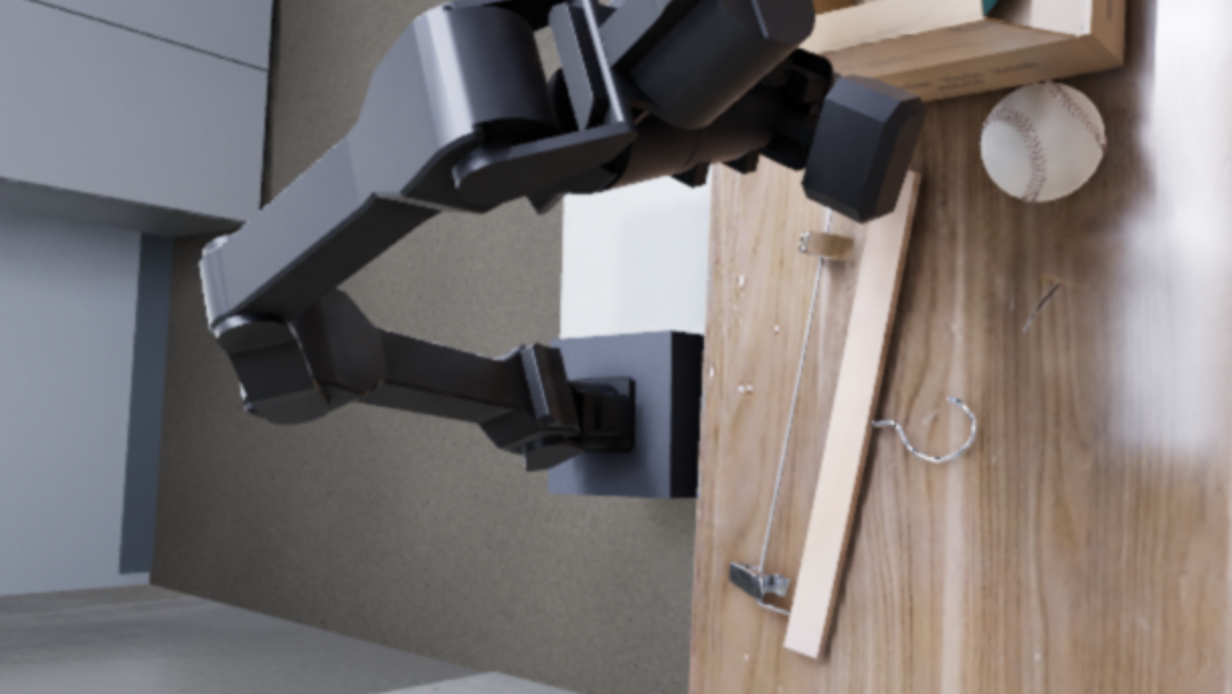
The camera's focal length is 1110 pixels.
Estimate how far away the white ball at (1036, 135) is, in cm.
67.4
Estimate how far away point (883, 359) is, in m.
0.784
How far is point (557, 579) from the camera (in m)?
2.157
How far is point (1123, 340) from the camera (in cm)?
69.2
